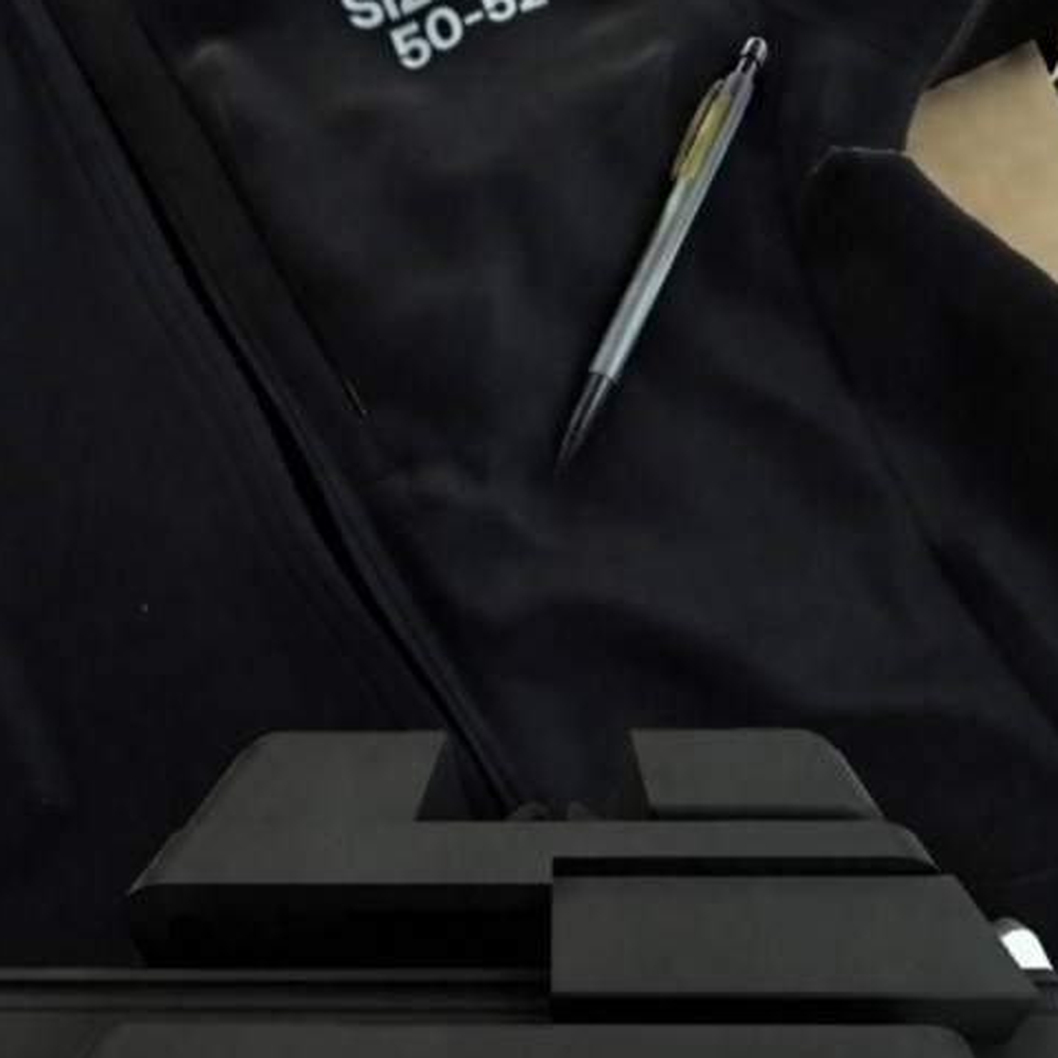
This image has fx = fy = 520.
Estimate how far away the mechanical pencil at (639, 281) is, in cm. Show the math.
Actual size ≈ 13.8 cm
Endpoints: (559, 452), (755, 37)
Apparent size = √((755 − 559)² + (452 − 37)²) = 459 px
Depth = focal length × actual size / apparent size = 520 × 13.8 / 459 = 15.6 cm
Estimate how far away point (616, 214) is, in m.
0.164
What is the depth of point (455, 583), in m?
0.161
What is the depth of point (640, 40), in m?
0.159
